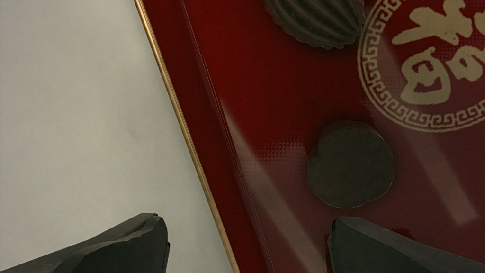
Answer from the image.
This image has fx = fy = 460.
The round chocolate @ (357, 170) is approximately 27 millimeters in width.
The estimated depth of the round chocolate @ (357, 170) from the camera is 148 millimeters.
